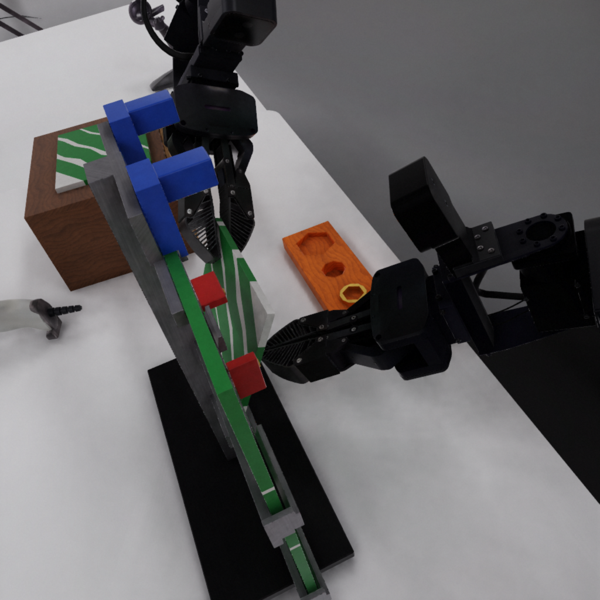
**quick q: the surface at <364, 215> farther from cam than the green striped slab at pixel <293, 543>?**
Yes

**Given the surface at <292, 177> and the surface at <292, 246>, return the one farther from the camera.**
surface at <292, 177>

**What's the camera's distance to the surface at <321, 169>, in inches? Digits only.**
33.1

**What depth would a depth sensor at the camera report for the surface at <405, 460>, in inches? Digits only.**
19.2

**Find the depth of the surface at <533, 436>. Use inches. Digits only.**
19.1

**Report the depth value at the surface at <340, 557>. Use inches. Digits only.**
16.8

